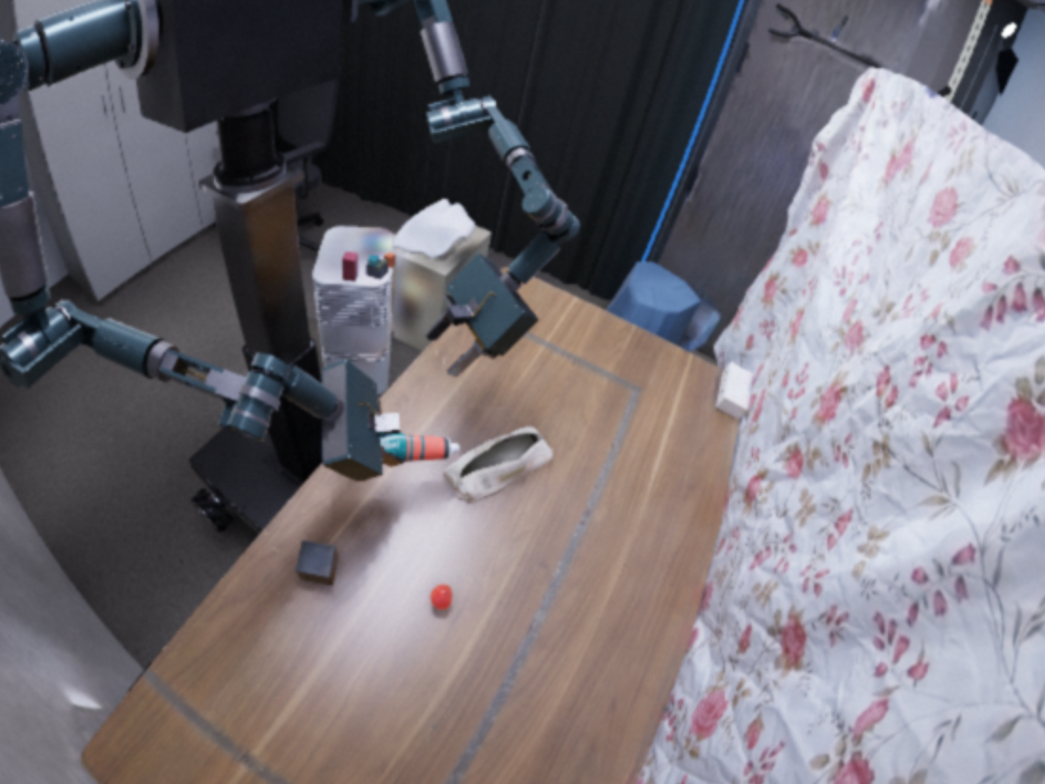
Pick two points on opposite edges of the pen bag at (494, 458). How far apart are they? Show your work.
Actual span ≈ 8.5 cm
Opposite edges: (485, 443), (509, 482)
Apparent span = √((509 − 485)² + (482 − 443)²) = 46 px
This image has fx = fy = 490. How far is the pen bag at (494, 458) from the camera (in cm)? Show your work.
Distance = focal length × actual span / apparent span = 490 × 8.5 / 46 = 90.5 cm
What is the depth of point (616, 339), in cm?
121.9
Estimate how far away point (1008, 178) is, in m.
0.306
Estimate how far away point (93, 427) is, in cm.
165.4
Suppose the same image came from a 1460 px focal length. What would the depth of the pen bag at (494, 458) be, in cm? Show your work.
Distance = focal length × actual span / apparent span = 1460 × 8.5 / 46 = 269.8 cm
